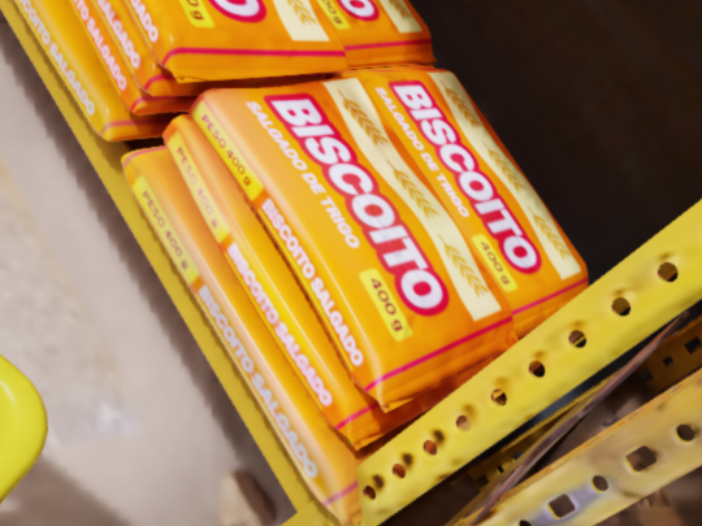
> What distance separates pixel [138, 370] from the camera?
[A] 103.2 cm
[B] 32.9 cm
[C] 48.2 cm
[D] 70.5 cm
D
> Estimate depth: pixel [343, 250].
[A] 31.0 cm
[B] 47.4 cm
B
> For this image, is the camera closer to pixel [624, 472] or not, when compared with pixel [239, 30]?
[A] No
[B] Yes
B
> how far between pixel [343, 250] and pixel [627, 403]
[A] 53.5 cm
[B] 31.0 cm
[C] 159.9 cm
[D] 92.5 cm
B
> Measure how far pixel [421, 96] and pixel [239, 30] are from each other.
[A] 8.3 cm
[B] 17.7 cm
B
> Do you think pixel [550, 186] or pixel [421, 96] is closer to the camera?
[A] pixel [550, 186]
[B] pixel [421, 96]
B
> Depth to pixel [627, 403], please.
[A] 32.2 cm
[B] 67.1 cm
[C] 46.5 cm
B
